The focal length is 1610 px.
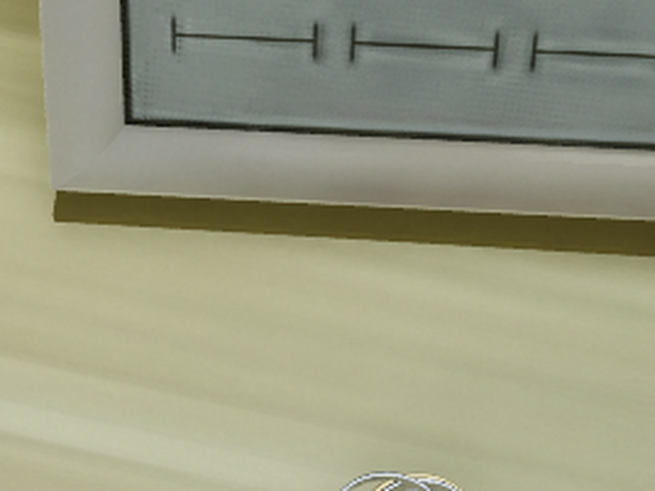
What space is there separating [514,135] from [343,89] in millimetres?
31

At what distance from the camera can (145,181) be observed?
0.285 meters

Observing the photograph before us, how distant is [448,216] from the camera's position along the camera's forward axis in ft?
0.971

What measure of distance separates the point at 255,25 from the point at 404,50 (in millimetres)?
26

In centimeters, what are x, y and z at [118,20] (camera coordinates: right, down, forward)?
(-3.6, -3.8, 27.2)

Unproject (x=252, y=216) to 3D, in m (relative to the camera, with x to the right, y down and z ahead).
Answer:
(-0.014, -0.005, 0.295)

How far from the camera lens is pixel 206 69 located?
27.8cm

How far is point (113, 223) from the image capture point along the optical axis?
0.296 m

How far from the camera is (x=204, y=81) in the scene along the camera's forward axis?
279mm

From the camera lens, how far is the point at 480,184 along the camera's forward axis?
0.282 meters

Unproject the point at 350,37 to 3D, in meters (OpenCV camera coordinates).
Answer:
(0.004, -0.036, 0.274)

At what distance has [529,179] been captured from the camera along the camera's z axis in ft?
0.922

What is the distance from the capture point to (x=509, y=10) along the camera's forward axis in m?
0.270

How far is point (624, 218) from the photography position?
11.38 inches
